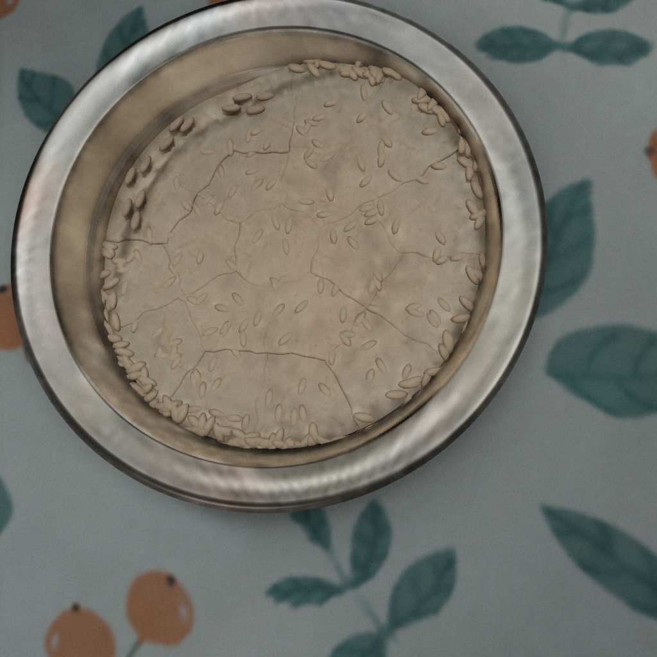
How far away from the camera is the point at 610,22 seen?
6.81 inches

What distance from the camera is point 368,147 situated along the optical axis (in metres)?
0.143

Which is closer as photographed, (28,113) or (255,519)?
(255,519)

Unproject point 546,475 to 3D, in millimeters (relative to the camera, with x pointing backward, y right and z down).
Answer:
(-150, 63, 42)

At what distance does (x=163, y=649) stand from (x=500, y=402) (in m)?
0.122

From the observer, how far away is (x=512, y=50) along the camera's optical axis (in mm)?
175

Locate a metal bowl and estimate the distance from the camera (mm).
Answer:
[60,253], 140 mm

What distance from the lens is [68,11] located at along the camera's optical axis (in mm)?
195

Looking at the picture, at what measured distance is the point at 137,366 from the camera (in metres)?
0.141

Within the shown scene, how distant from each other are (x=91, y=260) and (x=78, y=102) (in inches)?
1.68

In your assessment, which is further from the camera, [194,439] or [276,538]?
[276,538]

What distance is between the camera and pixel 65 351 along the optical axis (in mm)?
131

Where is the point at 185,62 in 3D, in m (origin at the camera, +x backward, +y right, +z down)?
(-0.146, -0.040, -0.074)

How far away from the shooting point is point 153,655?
152 mm

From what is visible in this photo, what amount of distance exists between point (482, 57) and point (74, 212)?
0.139m

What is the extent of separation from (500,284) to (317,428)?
2.23 inches

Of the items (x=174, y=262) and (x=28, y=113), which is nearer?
(x=174, y=262)

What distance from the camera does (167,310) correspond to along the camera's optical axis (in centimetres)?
14.5
